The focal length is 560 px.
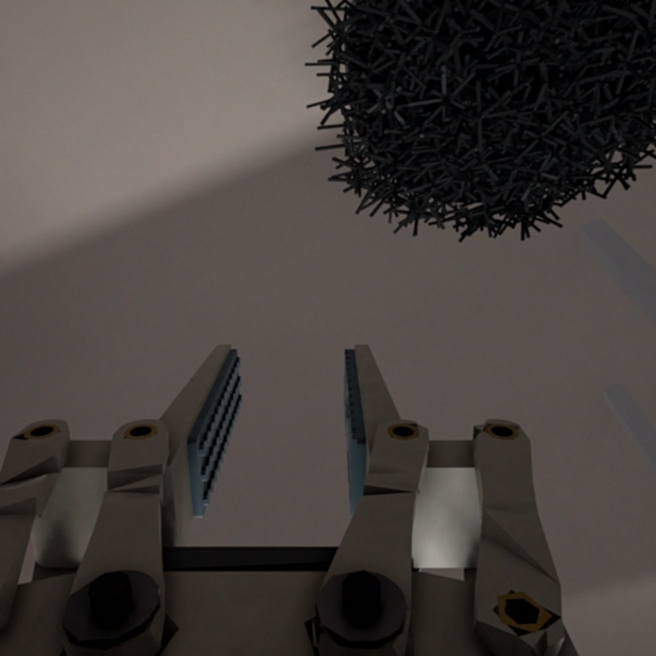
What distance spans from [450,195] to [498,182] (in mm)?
60

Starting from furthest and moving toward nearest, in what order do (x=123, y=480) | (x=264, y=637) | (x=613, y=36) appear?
(x=613, y=36) → (x=123, y=480) → (x=264, y=637)

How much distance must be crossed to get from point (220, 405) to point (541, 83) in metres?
0.531

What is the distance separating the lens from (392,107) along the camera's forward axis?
1.810 feet

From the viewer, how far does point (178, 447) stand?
10.7cm

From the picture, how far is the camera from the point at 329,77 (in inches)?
22.25

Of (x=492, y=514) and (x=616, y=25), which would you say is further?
(x=616, y=25)

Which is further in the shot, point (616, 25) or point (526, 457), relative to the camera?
point (616, 25)

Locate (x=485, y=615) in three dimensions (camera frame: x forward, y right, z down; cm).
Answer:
(6.3, 1.8, 3.3)

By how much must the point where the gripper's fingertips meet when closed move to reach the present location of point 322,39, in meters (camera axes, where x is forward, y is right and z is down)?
(0.384, 0.005, -0.299)

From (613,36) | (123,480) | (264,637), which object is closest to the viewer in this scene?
(264,637)

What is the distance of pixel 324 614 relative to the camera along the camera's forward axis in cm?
6.2

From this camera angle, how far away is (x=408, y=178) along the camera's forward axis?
1.980ft

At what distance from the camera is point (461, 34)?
499 millimetres

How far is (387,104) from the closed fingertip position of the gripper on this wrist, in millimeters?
455

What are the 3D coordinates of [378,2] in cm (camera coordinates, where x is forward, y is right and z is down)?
(51.4, 4.7, -29.9)

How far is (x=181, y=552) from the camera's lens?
80mm

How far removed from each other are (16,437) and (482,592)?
84 mm

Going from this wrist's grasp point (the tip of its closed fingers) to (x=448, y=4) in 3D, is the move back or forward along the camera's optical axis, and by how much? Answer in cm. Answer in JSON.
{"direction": "forward", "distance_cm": 32.3}

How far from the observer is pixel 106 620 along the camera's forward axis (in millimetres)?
61

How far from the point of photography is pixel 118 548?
7.4 cm

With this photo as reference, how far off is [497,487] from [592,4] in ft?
1.758

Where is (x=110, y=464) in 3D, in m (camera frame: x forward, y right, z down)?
(0.093, -0.036, 0.023)

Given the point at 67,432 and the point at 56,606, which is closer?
the point at 56,606

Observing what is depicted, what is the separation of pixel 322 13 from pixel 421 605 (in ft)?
1.852

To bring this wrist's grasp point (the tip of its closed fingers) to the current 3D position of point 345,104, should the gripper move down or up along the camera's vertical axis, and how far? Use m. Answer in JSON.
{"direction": "up", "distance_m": 0.244}

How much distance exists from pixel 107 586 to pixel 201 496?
2.20 inches
